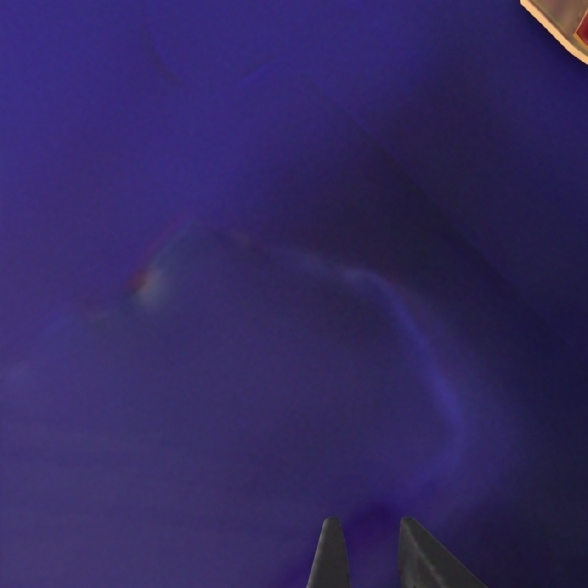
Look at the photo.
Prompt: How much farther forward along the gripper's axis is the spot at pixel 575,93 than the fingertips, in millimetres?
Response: roughly 145 mm

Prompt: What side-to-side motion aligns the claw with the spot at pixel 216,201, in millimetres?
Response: 49 mm left

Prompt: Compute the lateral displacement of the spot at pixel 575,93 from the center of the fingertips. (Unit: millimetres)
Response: 111 mm right

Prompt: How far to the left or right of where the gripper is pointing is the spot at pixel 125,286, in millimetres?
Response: 80 mm left

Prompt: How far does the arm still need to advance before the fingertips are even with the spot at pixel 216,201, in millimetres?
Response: roughly 96 mm

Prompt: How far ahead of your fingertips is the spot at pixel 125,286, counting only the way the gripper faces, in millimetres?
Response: roughly 74 mm

